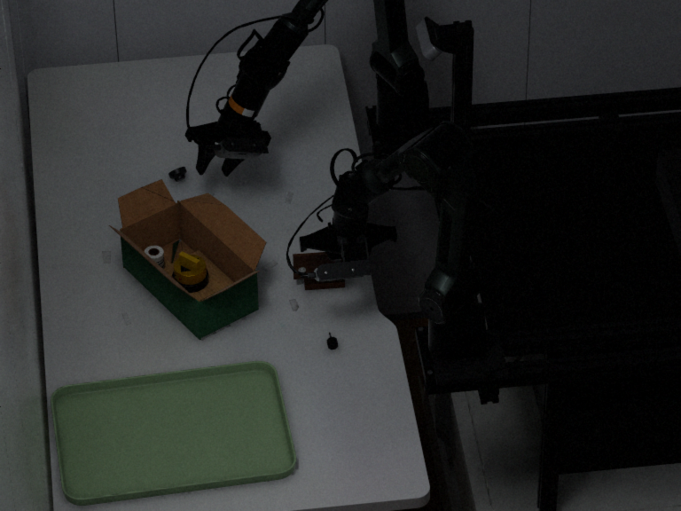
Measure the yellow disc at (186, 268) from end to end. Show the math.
Real span ≈ 5.8 cm
Opposite edges: (173, 265), (206, 274)
Span in pixels = √((206 - 173)² + (274 - 265)²) = 34 px
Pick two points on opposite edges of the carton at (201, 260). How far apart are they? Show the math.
Real span ≈ 30.4 cm
Opposite edges: (129, 192), (254, 311)
Span in pixels = √((254 - 129)² + (311 - 192)²) = 173 px
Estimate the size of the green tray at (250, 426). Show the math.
Real span ≈ 37.9 cm
Opposite edges: (56, 447), (287, 417)
Span in pixels = √((287 - 56)² + (447 - 417)²) = 233 px
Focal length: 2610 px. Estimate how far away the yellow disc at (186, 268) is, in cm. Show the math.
Depth = focal length · real span / span in pixels = 2610 · 5.8 / 34 = 445.2 cm
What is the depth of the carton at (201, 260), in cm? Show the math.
Depth = focal length · real span / span in pixels = 2610 · 30.4 / 173 = 458.6 cm
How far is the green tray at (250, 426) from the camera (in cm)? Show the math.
Depth = focal length · real span / span in pixels = 2610 · 37.9 / 233 = 424.5 cm
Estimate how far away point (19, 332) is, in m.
3.562
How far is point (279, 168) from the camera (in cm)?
476.1
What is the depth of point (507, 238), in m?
4.585
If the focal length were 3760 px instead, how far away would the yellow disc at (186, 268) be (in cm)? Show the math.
Depth = focal length · real span / span in pixels = 3760 · 5.8 / 34 = 641.4 cm
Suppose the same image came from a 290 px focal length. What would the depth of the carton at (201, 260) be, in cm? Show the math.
Depth = focal length · real span / span in pixels = 290 · 30.4 / 173 = 51.0 cm
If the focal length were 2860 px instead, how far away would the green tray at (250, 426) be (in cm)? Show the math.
Depth = focal length · real span / span in pixels = 2860 · 37.9 / 233 = 465.2 cm
